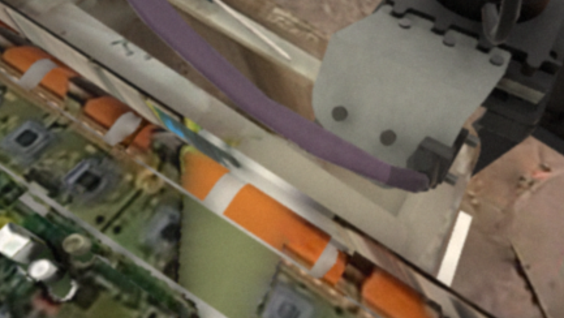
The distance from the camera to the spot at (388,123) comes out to 124 mm.
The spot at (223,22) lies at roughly 340 mm from the camera.
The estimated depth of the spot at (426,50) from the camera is 130 mm.
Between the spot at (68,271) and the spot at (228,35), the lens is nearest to the spot at (68,271).
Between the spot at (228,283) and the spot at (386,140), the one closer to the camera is the spot at (386,140).
